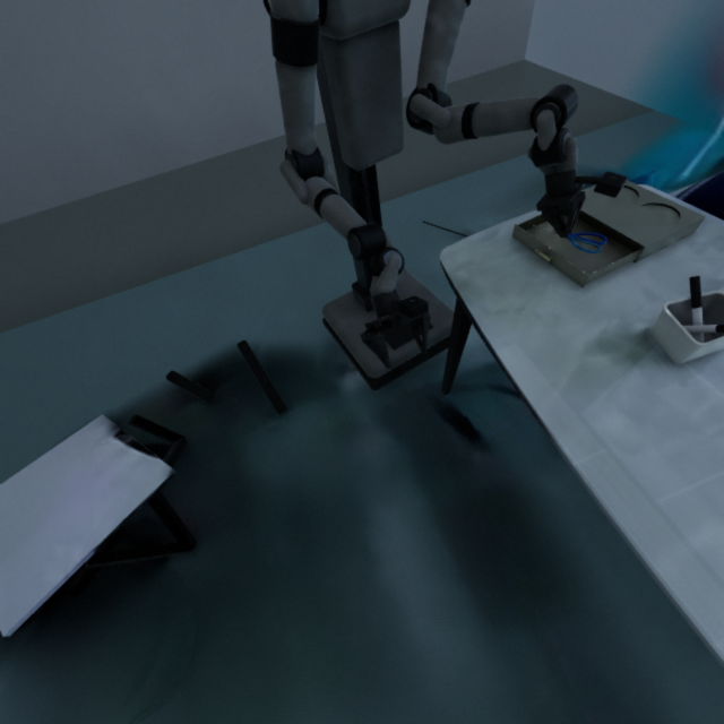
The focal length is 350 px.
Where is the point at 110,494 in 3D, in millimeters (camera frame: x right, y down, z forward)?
(-833, 440, 1152)

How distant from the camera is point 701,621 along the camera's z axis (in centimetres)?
44.2

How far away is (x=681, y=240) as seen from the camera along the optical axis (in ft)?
2.691

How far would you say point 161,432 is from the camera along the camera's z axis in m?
1.444

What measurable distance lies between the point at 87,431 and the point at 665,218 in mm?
1905

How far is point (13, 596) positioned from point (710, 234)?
2.090 meters

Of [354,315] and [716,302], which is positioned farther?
[354,315]

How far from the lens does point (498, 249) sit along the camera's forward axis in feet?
2.929

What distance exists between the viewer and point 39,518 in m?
1.139

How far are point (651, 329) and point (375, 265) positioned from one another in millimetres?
556

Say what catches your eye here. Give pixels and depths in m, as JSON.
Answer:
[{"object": "low table", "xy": [66, 485], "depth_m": 1.194}]

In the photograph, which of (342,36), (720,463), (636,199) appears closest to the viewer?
(720,463)

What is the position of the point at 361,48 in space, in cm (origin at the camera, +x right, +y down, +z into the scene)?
(-0.1, -68.6, 76.0)

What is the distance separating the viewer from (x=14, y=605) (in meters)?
0.998

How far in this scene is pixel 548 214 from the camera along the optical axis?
2.458 ft

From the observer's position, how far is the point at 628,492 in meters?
0.536

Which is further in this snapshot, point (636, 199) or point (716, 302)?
point (636, 199)

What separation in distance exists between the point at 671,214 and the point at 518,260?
0.356 meters
